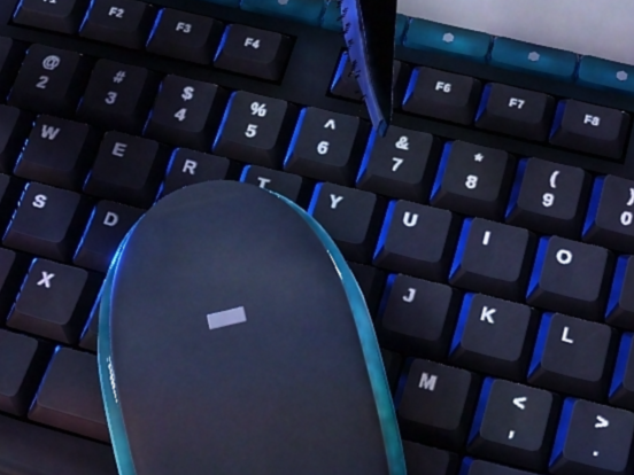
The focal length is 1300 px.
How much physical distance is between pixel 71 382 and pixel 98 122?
0.239 feet

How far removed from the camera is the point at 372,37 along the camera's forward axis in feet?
0.902

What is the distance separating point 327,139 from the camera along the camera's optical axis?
0.328 metres

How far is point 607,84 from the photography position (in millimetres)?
333

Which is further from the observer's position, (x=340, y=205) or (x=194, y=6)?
(x=194, y=6)

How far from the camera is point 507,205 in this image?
1.055ft

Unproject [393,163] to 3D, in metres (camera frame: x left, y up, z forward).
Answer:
(-0.019, 0.018, 0.324)

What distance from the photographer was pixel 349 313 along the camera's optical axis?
0.884ft

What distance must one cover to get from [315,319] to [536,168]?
0.084 metres

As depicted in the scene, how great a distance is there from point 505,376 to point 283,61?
0.103m

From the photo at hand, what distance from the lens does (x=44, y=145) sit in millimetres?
333

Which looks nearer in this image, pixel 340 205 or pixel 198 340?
pixel 198 340

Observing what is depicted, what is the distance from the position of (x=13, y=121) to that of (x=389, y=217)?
0.101 meters

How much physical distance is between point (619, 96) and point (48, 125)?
0.147 meters

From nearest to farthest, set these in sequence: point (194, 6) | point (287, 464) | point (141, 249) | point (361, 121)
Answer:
1. point (287, 464)
2. point (141, 249)
3. point (361, 121)
4. point (194, 6)

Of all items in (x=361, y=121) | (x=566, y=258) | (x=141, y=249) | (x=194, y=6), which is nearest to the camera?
(x=141, y=249)

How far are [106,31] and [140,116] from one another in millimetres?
28

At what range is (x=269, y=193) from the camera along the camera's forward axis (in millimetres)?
292

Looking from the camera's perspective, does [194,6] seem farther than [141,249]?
Yes

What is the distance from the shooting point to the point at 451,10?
37.4 centimetres

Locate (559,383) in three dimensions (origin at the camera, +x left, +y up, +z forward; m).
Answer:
(-0.056, -0.034, 0.299)

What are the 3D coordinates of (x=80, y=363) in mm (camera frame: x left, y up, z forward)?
(55, -30, 305)

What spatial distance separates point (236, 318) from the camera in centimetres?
26.5
